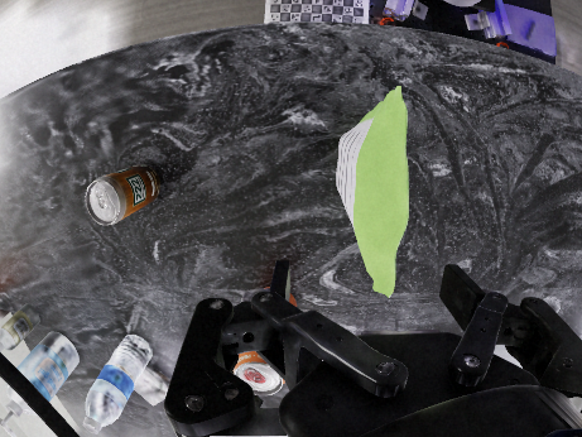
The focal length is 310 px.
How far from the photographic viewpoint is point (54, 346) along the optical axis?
1.612 ft

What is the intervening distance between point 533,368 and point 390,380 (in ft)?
0.264

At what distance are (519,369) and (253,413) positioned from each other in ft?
0.274

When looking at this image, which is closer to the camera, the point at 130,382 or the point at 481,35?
the point at 130,382

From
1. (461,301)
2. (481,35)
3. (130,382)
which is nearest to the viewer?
(461,301)

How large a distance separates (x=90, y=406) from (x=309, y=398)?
0.474 metres

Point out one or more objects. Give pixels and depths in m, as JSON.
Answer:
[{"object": "small water bottle", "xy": [102, 390], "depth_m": 0.362}, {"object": "small pump bottle", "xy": [27, 318], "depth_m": 0.486}, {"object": "green snack bag", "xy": [368, 181], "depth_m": 0.220}, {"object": "small brown can", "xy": [109, 205], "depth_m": 0.313}]

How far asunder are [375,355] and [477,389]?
3.3 cm

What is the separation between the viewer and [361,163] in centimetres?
23.2

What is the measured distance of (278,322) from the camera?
0.100 metres

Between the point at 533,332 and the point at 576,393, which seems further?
the point at 533,332

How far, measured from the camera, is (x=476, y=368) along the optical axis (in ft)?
0.219

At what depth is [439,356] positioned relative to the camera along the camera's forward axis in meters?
0.082

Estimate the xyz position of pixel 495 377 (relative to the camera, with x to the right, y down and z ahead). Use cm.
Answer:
(6.1, 4.7, 6.9)

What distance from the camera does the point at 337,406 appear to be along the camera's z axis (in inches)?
2.63

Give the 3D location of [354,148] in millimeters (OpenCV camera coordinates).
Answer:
(53, -61, 257)

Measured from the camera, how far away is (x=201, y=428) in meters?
0.060

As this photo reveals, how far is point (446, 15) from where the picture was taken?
49.0cm
